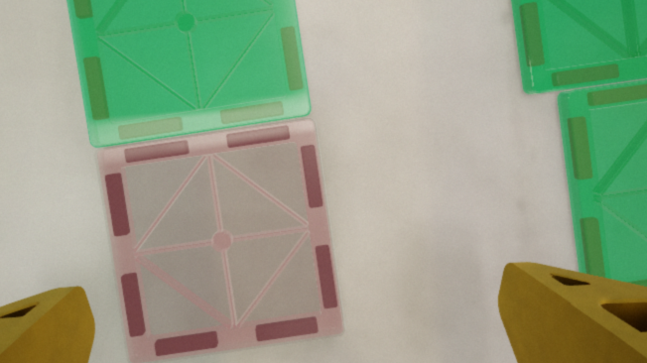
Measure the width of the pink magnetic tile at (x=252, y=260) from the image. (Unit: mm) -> 74
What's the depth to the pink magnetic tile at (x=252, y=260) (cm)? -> 14.1
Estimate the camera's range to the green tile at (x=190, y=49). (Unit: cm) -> 13.9
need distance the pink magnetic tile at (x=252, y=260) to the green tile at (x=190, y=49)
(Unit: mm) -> 73
